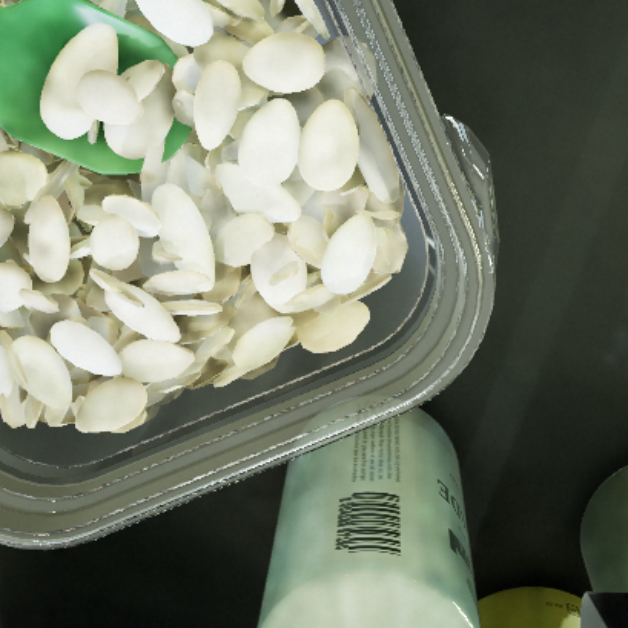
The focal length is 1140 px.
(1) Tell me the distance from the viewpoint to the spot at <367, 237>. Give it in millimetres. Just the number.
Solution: 246
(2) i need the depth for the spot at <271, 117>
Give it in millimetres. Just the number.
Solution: 239
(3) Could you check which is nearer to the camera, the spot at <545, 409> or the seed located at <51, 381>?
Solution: seed located at <51, 381>
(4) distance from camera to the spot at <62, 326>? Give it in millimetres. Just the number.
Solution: 256
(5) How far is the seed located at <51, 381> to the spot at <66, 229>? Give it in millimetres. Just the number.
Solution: 35
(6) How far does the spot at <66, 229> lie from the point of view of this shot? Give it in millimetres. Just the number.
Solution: 252
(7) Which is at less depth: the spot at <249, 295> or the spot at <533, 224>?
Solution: spot at <249, 295>
